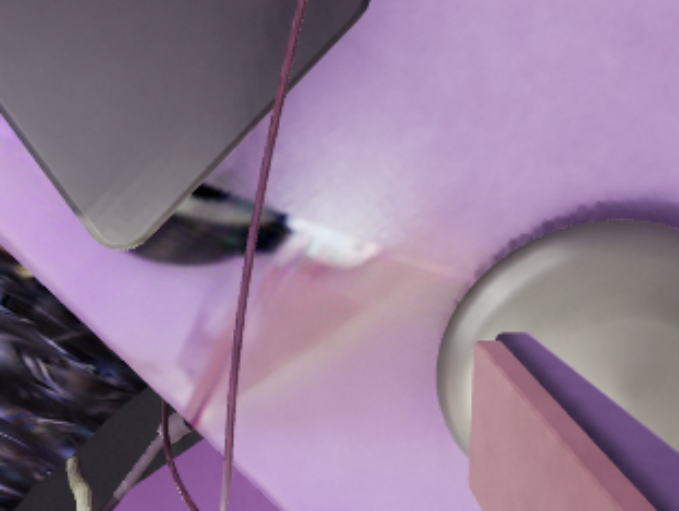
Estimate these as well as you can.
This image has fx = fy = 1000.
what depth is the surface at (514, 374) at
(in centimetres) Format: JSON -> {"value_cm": 11.8}
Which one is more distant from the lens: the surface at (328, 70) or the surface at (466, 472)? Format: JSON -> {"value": "surface at (466, 472)"}
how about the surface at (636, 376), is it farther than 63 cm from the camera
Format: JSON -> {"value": false}
